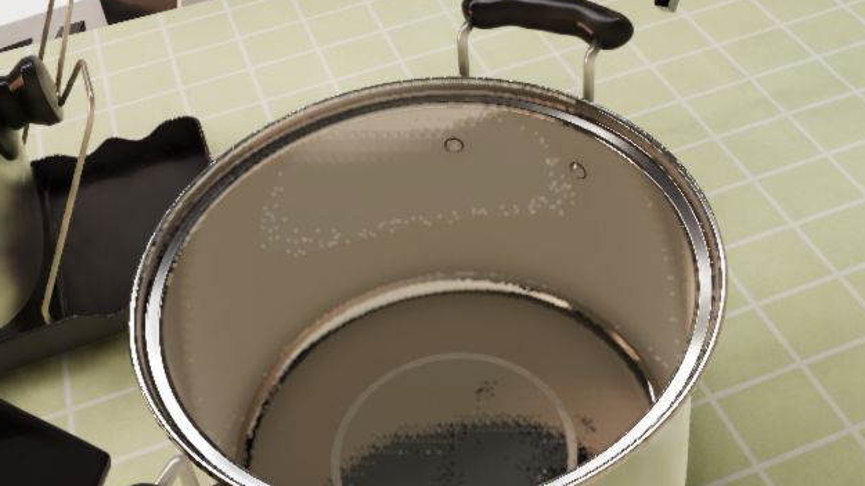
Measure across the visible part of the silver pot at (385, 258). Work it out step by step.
True size ≈ 22.8 cm
Edge pixels: (148, 243), (723, 243)
Size in the image = 723 - 148 = 575 px
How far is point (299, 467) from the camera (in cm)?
50.9
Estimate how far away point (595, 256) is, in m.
0.531
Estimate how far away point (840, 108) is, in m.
0.664
